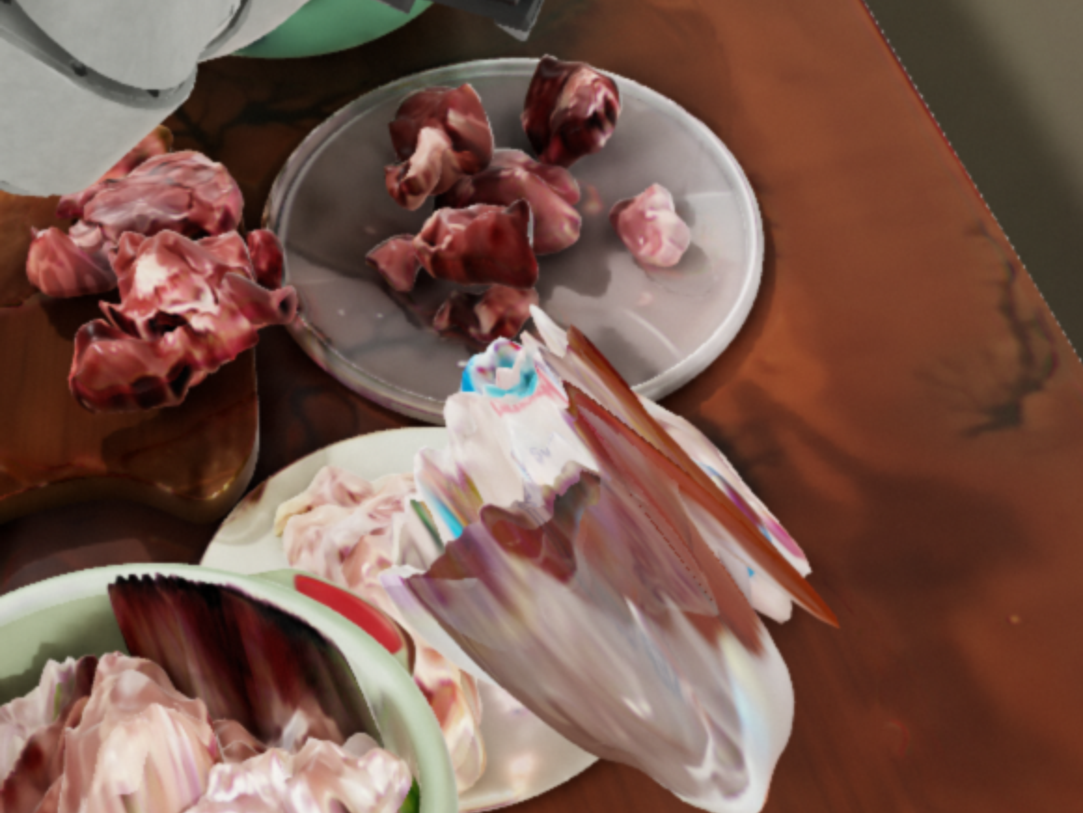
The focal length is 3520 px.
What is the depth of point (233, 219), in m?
1.929
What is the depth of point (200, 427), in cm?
185.6
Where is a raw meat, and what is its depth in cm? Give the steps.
Pixel: (166, 748)
Opposite edges: (65, 751), (208, 784)
Span in pixels = sqrt((208 - 65)**2 + (784 - 751)**2) = 147 px
Actual span ~ 7.0 cm
Depth = focal length * actual span / span in pixels = 3520 * 7.0 / 147 = 167.6 cm
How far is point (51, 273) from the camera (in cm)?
189.5
